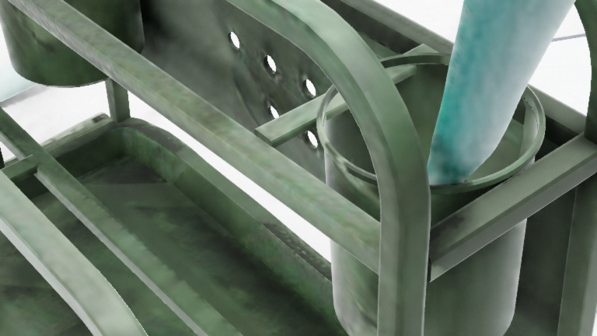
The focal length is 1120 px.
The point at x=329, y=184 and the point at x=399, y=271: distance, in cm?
7.1 cm

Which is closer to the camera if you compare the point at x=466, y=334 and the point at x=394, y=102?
the point at x=394, y=102

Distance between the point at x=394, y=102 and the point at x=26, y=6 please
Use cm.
21.7 cm

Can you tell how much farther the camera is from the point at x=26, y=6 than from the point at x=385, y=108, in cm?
16.5 cm

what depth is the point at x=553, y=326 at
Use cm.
42.5 cm

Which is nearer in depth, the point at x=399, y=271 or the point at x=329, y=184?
the point at x=399, y=271

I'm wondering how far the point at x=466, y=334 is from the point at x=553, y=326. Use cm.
5.6 cm

